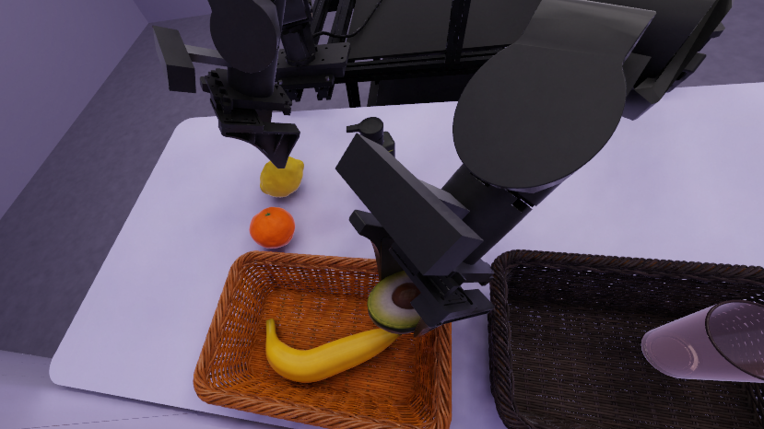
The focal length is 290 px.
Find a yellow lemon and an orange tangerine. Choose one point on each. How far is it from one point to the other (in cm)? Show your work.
Yellow lemon: at (285, 181), depth ≈ 49.3 cm
Orange tangerine: at (269, 228), depth ≈ 43.7 cm
Gap in the image plane ≈ 8.7 cm
Depth gap = 49.3 - 43.7 = 5.6 cm
Distance = √(gap in the image plane² + depth gap²) = √(8.7² + 5.6²) = 10.3 cm
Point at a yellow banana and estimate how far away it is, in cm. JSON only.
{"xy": [288, 363], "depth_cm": 35.6}
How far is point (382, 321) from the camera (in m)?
0.267
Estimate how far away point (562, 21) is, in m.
0.103
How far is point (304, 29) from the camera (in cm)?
54.1
